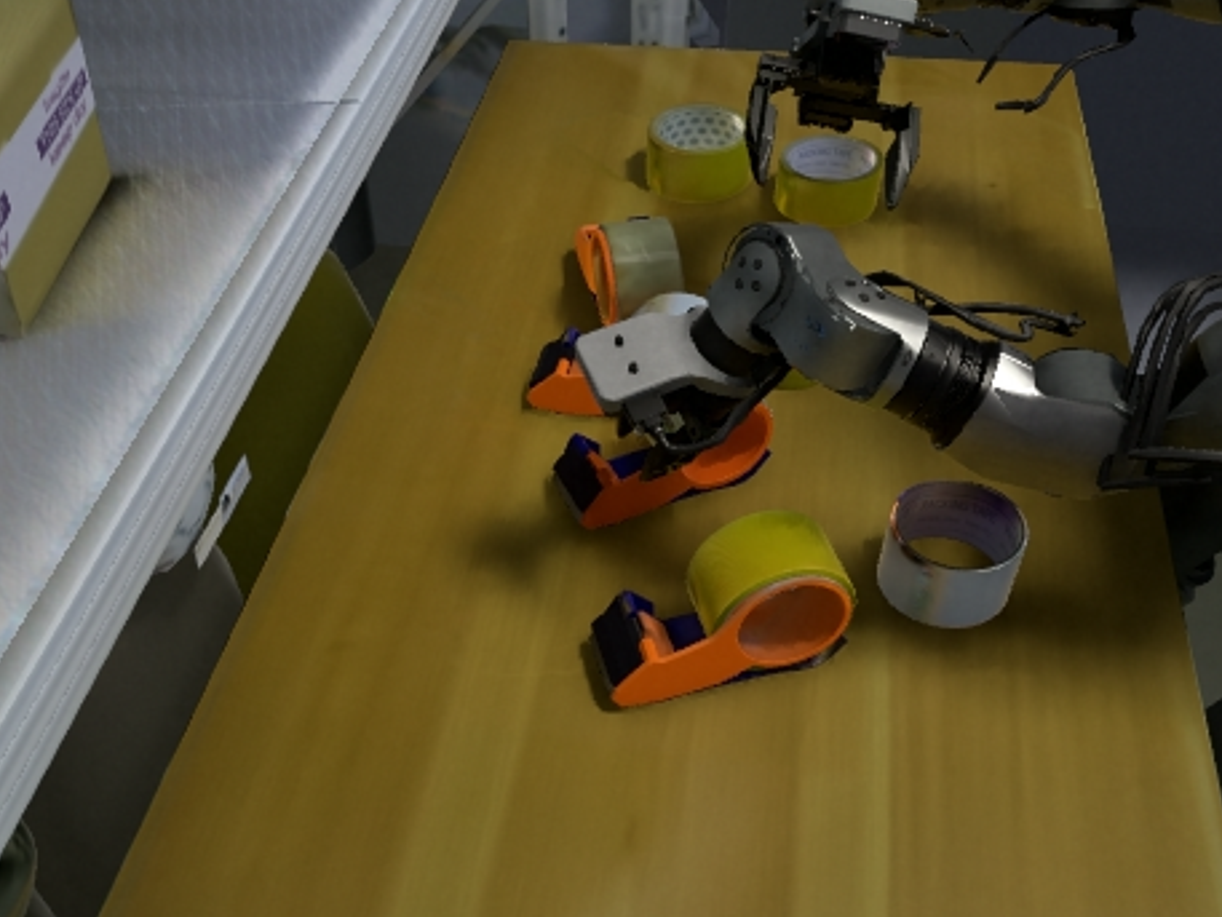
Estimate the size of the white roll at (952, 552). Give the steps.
Physical size: about 9.9 cm
Opposite edges: (934, 625), (970, 481)
Apparent size = sqrt((970 - 934)^2 + (625 - 481)^2) = 148 px
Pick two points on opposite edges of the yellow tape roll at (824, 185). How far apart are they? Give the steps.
Physical size: about 8.9 cm
Opposite edges: (778, 172), (879, 187)
Apparent size = sqrt((879 - 778)^2 + (187 - 172)^2) = 102 px
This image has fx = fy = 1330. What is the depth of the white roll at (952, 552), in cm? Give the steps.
Distance = focal length * physical size / apparent size = 1330 * 9.9 / 148 = 89.0 cm
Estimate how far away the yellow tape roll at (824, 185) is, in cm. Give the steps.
Distance = focal length * physical size / apparent size = 1330 * 8.9 / 102 = 116.0 cm
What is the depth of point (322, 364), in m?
1.331
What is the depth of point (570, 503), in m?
0.929
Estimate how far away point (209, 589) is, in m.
1.107
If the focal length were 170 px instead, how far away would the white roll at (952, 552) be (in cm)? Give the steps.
Distance = focal length * physical size / apparent size = 170 * 9.9 / 148 = 11.4 cm
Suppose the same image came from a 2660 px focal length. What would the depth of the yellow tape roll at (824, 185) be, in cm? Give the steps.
Distance = focal length * physical size / apparent size = 2660 * 8.9 / 102 = 232.1 cm
